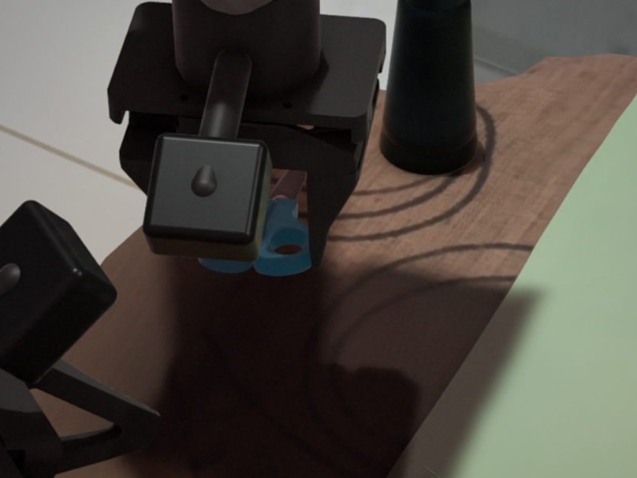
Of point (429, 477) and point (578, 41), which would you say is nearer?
point (429, 477)

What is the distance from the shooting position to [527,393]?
1159 millimetres

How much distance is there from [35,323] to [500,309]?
0.414 meters

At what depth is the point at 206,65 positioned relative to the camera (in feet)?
3.378

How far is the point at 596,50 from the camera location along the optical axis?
7.223 feet

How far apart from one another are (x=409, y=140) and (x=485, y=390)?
15.7 centimetres

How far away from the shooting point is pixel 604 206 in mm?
1255

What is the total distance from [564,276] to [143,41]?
0.254 metres

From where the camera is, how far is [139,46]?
1.064m

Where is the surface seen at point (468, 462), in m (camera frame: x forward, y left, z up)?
(1.128, -0.063, -0.094)

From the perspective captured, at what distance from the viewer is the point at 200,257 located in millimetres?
991

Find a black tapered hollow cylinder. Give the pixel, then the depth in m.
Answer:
(433, 131), 1.261 m

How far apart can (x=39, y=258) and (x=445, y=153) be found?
46.3 centimetres

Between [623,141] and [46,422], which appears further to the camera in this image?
[623,141]

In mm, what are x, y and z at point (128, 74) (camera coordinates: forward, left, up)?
(1050, 74, 64)

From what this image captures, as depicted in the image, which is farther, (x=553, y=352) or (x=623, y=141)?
(x=623, y=141)

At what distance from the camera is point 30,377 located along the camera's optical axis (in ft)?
2.750

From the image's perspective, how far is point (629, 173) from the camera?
127.3 cm
